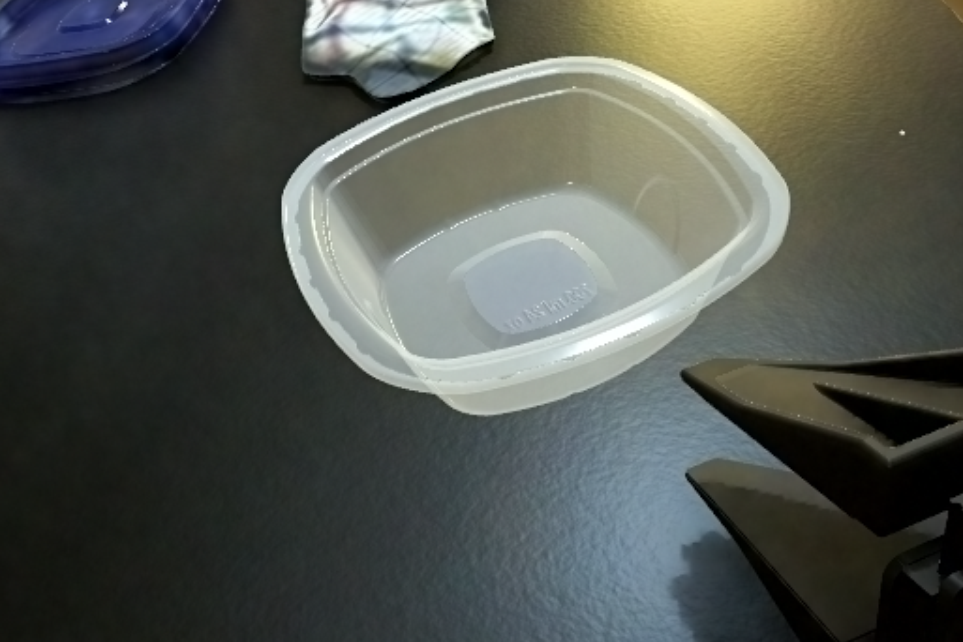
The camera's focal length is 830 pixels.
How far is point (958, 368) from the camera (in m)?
0.206
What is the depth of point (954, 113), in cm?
39.5
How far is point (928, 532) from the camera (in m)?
0.226
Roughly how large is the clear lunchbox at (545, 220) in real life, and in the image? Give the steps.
Real size ≈ 17.8 cm
Opposite edges: (326, 330), (736, 125)
Size in pixels = √((736 − 326)² + (330 − 125)²) = 458 px
